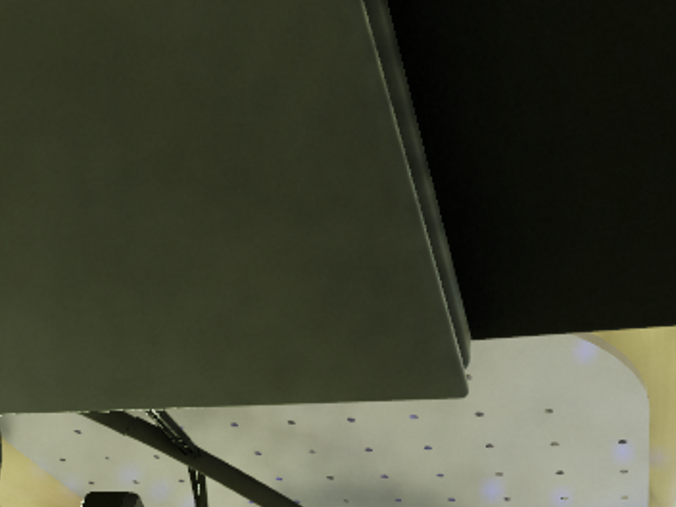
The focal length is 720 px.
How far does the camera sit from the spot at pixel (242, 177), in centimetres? 14.3
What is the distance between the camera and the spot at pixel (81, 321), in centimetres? 18.9
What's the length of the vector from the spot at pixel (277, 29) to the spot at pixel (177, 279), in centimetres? 7.3
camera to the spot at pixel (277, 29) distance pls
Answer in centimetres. 11.7
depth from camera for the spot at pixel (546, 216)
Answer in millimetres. 169
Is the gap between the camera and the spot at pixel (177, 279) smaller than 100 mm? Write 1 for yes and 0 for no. 0
